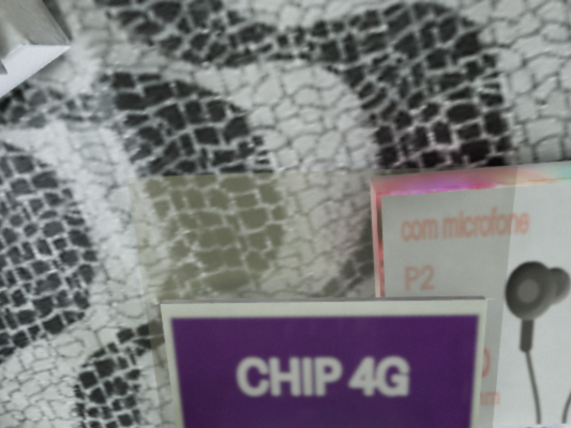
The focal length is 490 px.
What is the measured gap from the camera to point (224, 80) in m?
0.146

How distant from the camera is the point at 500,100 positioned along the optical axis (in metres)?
0.140

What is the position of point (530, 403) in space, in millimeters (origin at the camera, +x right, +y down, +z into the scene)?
(72, 55, 143)

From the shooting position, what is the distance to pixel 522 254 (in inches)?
5.15

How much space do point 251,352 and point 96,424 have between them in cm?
12.6

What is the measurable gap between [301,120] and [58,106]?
2.91 inches

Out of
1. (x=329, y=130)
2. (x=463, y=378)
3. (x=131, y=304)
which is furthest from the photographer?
(x=131, y=304)

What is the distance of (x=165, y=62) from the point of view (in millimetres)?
145

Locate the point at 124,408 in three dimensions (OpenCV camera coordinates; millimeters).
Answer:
(-58, 71, 180)

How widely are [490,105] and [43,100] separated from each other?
0.434ft

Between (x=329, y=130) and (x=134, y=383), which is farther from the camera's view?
(x=134, y=383)

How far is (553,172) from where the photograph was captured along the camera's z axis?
0.430 ft

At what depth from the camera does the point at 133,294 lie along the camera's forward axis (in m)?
0.168

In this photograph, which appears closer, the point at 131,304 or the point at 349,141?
the point at 349,141

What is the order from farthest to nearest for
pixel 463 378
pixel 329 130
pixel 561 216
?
pixel 329 130 > pixel 561 216 > pixel 463 378

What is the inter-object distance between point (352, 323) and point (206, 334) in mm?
26

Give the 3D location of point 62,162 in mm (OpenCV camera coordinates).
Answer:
(-71, -16, 157)

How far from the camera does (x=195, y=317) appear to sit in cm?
8.8

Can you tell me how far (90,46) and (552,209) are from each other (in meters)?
0.135

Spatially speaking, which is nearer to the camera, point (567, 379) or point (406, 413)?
point (406, 413)

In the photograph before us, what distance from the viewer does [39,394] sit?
0.607ft

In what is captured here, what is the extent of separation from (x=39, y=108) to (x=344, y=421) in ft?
0.414

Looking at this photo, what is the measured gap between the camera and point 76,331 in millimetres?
175
